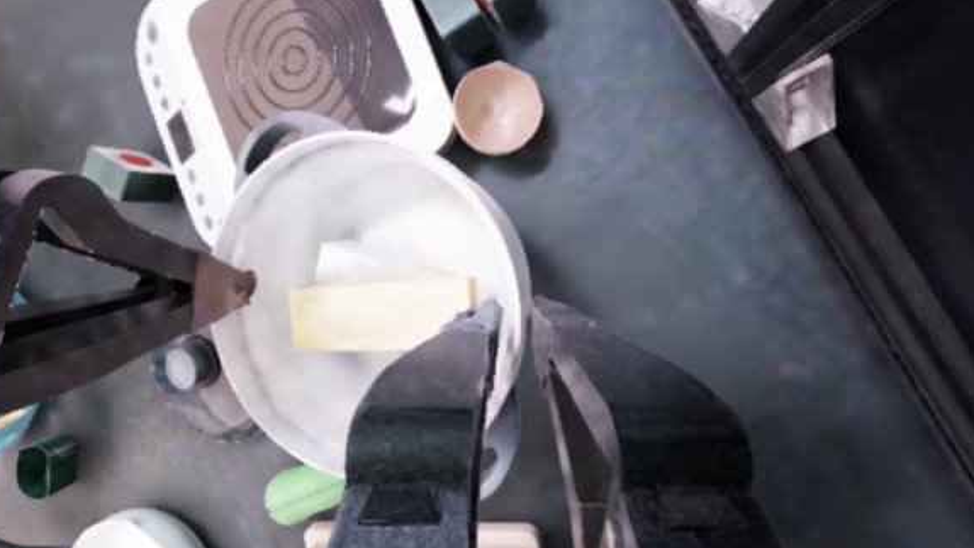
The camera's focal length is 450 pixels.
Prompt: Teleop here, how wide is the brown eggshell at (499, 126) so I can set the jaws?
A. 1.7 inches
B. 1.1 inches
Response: A

